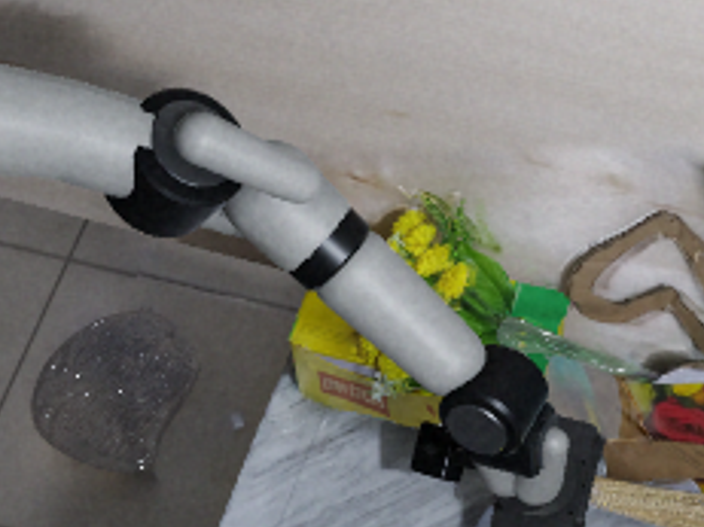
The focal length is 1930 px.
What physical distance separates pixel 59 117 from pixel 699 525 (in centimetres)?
67.6

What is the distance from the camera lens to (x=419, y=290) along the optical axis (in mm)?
1344

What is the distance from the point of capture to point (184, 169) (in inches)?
50.32

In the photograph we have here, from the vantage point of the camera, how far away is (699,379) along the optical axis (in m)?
1.551

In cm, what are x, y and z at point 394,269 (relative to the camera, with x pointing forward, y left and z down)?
(133.9, -3.0, 0.4)

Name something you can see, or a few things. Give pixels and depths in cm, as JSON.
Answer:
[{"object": "translucent grey glittery sheet", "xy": [135, 370], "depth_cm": 250.8}]

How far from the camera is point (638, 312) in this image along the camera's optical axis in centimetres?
161.5

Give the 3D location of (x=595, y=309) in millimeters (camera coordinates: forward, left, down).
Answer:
(1637, -207, 39)

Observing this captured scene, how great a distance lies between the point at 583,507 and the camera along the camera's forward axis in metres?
1.517

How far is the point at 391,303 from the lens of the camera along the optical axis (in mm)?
1334

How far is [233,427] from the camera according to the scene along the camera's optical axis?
2500 mm

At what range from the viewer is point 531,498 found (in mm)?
1448
